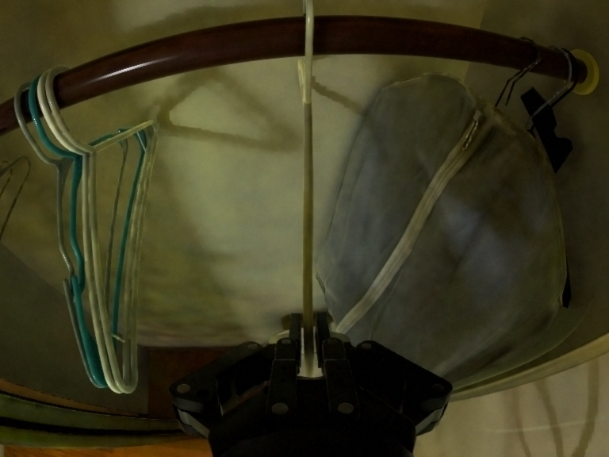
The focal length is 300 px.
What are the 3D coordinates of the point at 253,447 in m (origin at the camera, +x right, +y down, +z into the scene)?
(-0.014, 0.061, 0.069)

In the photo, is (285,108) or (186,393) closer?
(186,393)

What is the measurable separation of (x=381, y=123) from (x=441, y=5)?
0.755 ft

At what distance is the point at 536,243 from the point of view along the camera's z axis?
227 millimetres

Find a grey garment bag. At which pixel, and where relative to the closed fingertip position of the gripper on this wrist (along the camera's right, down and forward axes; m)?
[403, 266], offset (0.151, -0.009, 0.247)

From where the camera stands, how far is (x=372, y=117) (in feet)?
1.630

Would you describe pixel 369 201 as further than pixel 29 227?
No

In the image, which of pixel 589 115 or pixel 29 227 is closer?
pixel 589 115

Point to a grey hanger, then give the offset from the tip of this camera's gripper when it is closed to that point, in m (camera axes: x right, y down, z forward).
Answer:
(67,163), offset (-0.256, -0.136, 0.043)

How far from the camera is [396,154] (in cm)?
43.3

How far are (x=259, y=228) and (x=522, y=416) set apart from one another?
0.700 m

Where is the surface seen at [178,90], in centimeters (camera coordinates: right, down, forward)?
(-21.0, -23.1, 43.9)

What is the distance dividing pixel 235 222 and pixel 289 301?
559mm

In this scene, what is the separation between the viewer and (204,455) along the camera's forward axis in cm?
137.9

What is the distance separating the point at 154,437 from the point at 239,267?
0.596 metres

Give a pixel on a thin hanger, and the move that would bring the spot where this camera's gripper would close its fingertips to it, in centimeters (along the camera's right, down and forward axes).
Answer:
[90,269], offset (-19.6, -3.1, 1.8)

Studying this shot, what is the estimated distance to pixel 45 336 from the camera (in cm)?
83.7

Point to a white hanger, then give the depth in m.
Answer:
[308,328], 0.181 m

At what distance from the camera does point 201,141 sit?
1.752 feet

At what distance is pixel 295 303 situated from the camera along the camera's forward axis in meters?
1.217

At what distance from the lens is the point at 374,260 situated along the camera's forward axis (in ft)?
1.787
